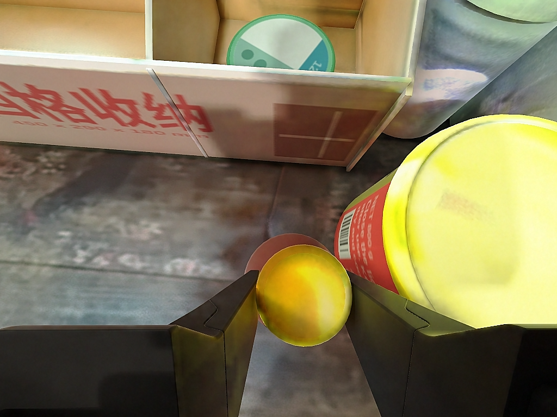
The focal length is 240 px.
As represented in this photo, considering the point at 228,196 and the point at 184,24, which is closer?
the point at 184,24

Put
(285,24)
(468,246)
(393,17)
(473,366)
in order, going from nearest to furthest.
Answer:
(473,366) → (468,246) → (393,17) → (285,24)

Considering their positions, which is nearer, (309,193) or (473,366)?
(473,366)

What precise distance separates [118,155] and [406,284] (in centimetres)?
29.0

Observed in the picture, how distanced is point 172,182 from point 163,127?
6.5 centimetres

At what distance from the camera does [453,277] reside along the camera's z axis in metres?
0.117

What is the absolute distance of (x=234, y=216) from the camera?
9.73 inches

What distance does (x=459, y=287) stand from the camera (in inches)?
4.56

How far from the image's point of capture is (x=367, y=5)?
0.226m

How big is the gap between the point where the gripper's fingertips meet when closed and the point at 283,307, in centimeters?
2.6

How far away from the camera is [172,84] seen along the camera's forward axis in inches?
6.03

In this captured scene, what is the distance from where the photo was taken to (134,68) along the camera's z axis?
14.2cm

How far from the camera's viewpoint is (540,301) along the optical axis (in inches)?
4.52

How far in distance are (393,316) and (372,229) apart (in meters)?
0.095

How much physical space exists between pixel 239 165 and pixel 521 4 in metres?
0.222

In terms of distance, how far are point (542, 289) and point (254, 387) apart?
21.2cm

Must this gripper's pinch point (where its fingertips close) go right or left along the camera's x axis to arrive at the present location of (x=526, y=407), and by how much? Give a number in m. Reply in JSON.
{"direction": "right", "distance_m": 0.030}

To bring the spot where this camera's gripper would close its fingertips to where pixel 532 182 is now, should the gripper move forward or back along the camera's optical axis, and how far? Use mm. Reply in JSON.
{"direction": "forward", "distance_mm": 20}

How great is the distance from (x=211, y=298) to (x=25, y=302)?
272 mm

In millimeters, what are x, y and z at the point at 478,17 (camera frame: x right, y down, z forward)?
(115, -111, 141)

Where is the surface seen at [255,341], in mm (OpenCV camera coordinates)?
(-21, 121, 221)

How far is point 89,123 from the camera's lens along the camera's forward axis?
209 mm

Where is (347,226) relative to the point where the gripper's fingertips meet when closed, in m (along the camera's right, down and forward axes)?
(0.051, -0.017, 0.099)

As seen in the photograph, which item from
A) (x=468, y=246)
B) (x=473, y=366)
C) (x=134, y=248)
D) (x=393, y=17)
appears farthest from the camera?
(x=134, y=248)

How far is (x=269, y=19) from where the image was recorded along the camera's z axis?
20.4 centimetres

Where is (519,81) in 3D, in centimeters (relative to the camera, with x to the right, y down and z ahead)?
(19.0, -10.0, 19.2)
